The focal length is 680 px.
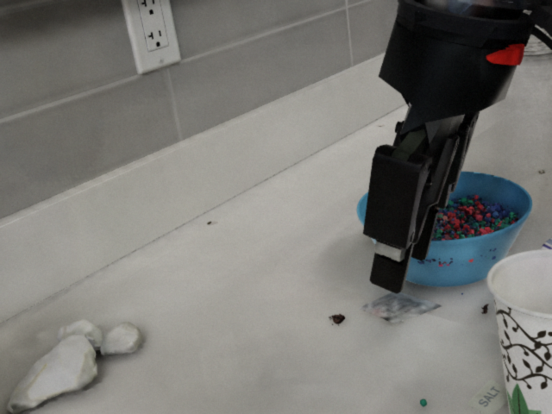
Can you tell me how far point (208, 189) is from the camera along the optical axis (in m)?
0.932

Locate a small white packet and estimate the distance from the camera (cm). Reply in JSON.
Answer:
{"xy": [488, 401], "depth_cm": 51.7}

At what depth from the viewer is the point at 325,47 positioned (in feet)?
3.627

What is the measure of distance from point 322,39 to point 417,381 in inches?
26.81

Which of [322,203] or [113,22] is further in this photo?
[322,203]

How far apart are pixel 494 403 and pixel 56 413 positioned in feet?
1.174

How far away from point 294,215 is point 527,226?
0.285m

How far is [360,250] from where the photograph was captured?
2.539 ft

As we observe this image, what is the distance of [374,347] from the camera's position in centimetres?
60.4

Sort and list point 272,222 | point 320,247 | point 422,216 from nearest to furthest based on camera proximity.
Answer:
point 422,216 < point 320,247 < point 272,222

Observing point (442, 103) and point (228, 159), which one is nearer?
point (442, 103)

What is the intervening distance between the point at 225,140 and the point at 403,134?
1.906 ft

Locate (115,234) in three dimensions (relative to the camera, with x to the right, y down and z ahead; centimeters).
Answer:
(-19.4, 3.3, 82.6)

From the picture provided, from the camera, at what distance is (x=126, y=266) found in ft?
2.689

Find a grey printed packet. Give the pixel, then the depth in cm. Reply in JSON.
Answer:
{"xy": [385, 308], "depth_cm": 65.3}

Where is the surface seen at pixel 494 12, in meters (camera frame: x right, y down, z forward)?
(0.113, -0.101, 0.354)

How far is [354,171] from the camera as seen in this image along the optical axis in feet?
3.293

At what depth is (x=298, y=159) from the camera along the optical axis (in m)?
1.071

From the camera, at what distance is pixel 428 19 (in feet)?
1.176
